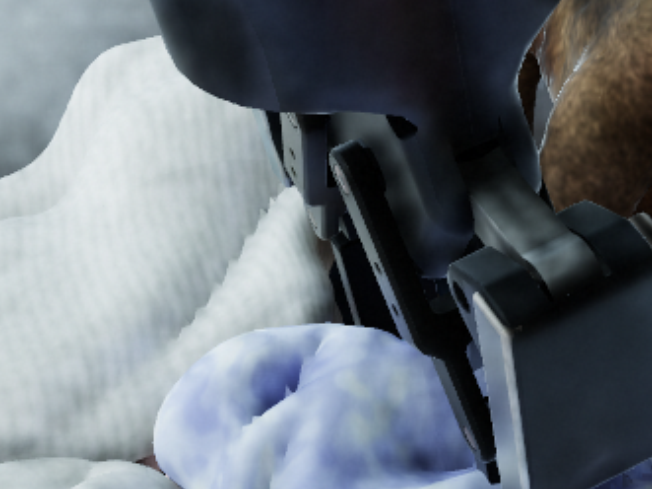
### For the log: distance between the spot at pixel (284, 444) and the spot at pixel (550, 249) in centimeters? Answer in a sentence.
Measured point to point, the spot at pixel (284, 444) and the spot at pixel (550, 249) are 10.1 centimeters apart.

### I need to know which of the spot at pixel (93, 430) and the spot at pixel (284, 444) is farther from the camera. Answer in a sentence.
Of the spot at pixel (93, 430) and the spot at pixel (284, 444), the camera is farther from the spot at pixel (93, 430).

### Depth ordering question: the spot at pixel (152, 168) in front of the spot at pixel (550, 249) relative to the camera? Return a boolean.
False

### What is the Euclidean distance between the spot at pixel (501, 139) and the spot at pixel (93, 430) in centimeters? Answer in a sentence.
A straight line from the spot at pixel (501, 139) to the spot at pixel (93, 430) would be 15.8 centimeters long.

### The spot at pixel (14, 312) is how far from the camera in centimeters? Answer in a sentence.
The spot at pixel (14, 312) is at a depth of 34.1 centimeters.

